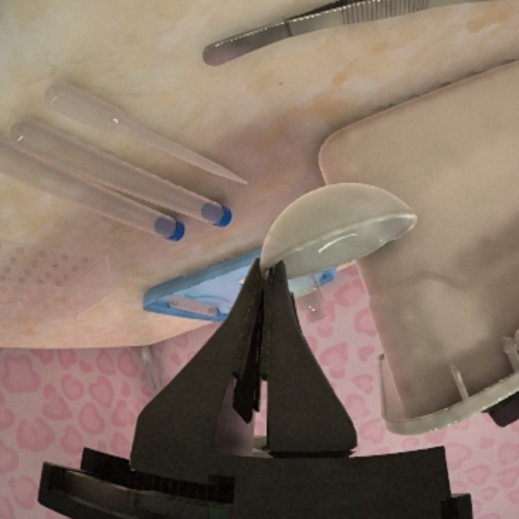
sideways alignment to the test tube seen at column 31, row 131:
Left 9.3 centimetres.
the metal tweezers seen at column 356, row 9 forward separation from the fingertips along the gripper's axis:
5.6 centimetres.
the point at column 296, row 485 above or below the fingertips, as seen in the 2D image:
Below.
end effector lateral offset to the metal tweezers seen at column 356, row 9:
Right 3.4 centimetres.
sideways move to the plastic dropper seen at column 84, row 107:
Left 6.8 centimetres.
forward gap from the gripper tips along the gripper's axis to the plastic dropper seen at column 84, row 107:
2.1 centimetres.
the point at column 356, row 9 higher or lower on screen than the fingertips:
Higher.
